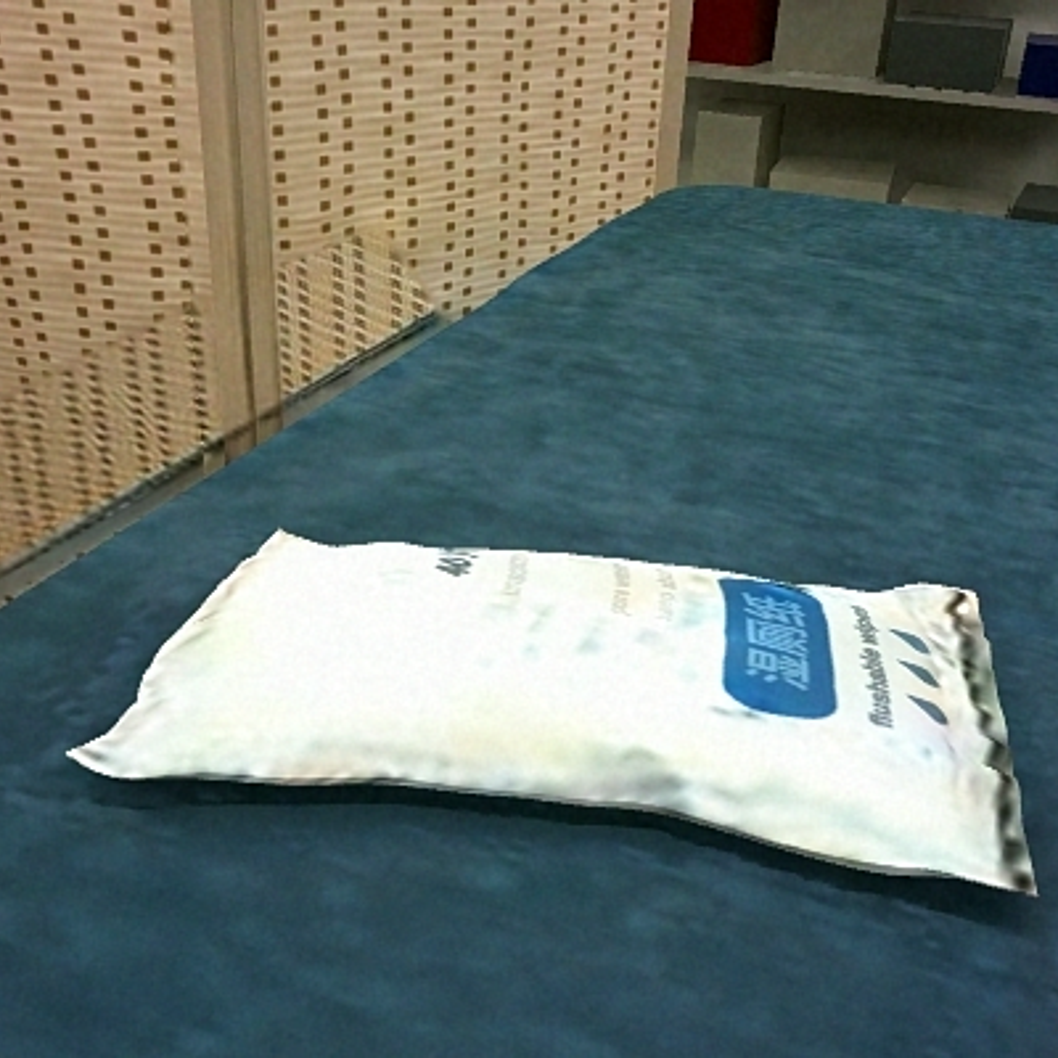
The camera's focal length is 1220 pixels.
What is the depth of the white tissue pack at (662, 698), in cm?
27.4
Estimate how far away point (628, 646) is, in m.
0.276
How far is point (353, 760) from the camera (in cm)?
25.5
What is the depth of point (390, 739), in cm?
25.6
